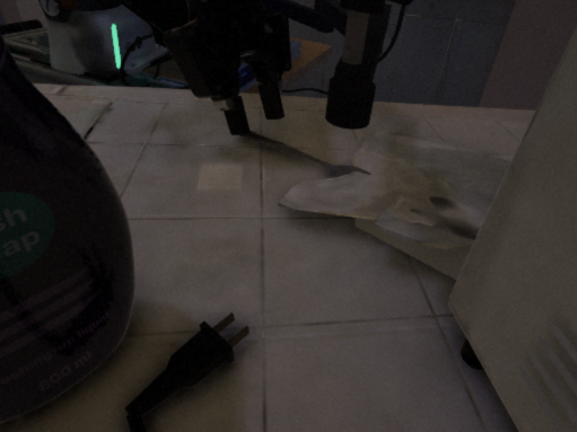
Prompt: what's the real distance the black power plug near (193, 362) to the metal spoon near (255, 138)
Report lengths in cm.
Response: 26.6 cm

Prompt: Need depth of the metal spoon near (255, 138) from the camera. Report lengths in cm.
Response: 41.4 cm

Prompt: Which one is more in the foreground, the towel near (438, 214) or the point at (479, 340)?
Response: the point at (479, 340)

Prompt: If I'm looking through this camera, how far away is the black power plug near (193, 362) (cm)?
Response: 20.1 cm

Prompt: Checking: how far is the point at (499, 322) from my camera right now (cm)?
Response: 17.6 cm

